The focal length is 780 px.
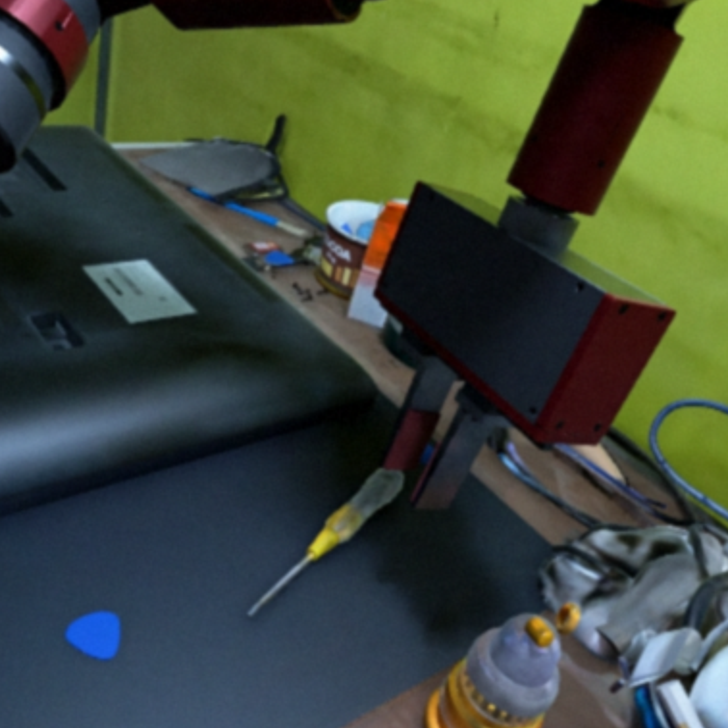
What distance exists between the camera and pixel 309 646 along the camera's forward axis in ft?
1.432

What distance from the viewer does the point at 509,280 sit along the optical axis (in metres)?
0.391

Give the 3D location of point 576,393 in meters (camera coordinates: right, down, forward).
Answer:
(0.094, 0.014, 0.361)

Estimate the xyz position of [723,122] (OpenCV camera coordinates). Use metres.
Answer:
(0.263, -0.178, 0.618)

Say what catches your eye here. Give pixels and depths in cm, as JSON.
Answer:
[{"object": "clear bit set cover", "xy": [520, 650], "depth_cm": 36.8}, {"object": "clear handled yellow screwdriver", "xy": [366, 501], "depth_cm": 52.7}, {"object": "desk mat", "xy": [418, 588], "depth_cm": 49.7}]

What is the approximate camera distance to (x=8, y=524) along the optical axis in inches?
17.53

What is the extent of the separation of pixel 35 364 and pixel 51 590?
0.156 meters

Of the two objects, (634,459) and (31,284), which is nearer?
(31,284)

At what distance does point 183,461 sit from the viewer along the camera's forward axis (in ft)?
1.735

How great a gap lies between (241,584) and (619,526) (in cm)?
29.0

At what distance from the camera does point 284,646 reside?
1.415 feet

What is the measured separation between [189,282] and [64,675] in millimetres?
351

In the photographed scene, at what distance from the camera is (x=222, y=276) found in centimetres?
66.9

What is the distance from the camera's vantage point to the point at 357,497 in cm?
52.8

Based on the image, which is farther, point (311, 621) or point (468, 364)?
point (311, 621)

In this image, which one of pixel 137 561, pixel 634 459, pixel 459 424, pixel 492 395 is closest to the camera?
pixel 492 395

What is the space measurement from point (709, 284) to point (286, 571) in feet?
1.327

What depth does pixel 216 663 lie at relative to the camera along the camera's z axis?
1.344 feet
